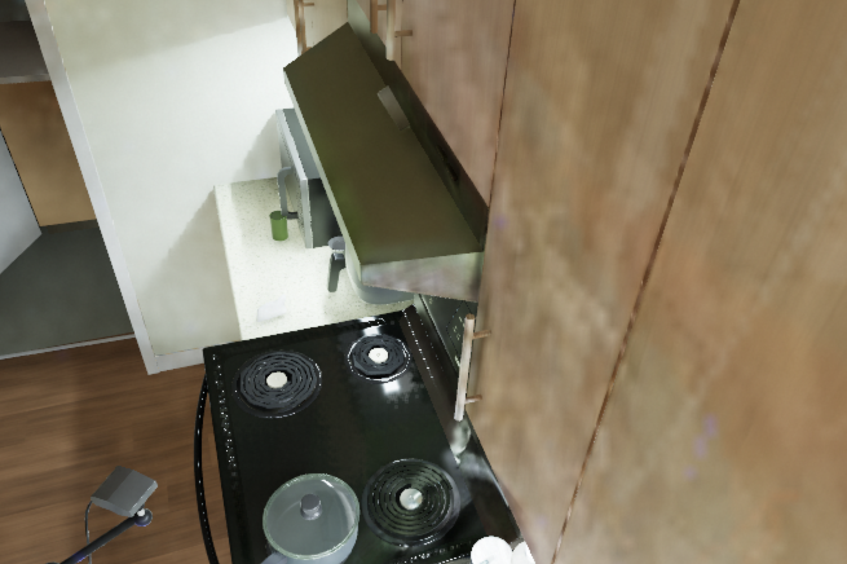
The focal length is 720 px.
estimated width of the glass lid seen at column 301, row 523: 0.19 meters
